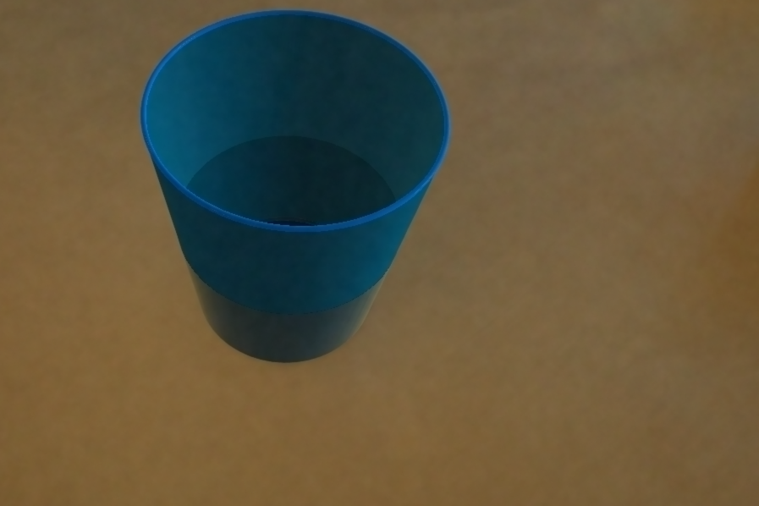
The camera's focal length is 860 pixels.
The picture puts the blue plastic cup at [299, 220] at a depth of 25.6 centimetres.
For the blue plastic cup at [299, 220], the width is 7.6 centimetres.
